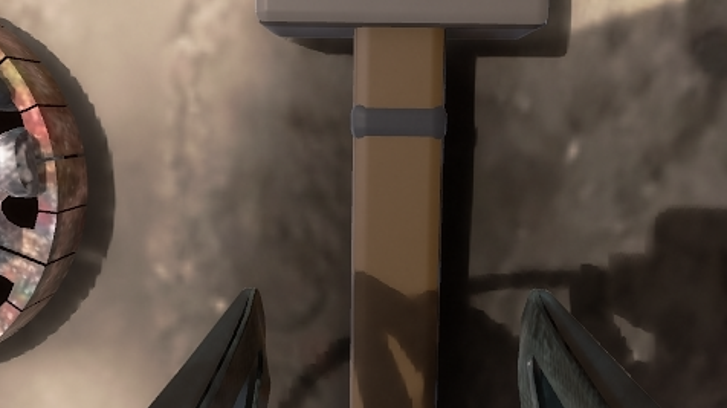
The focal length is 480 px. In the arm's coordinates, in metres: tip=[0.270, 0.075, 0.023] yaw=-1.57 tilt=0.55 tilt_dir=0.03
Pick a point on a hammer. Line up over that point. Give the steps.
Hammer: pixel (393, 336)
Going straight down, the gripper lands at: (387, 266)
Offset right in the picture ≈ 0.002 m
Offset up in the picture ≈ -0.021 m
Picture right, in the arm's axes = (cos(yaw), sin(yaw)) = (cos(-1.57), sin(-1.57)) = (0.001, -1.000)
Picture up, in the arm's axes = (-sin(yaw), cos(yaw)) = (1.000, 0.001)
Move = offset right × picture right + offset up × picture up = 0.002 × (0.001, -1.000) + (-0.021) × (1.000, 0.001) = (-0.021, -0.002) m
New position = tip + move = (0.270, 0.075) + (-0.021, -0.002) = (0.249, 0.073) m
Distance to move = √((-0.021)² + (-0.002)²) = 0.021 m
Lined up already (within 0.02 m)? 0.021 ≥ 0.02, so no
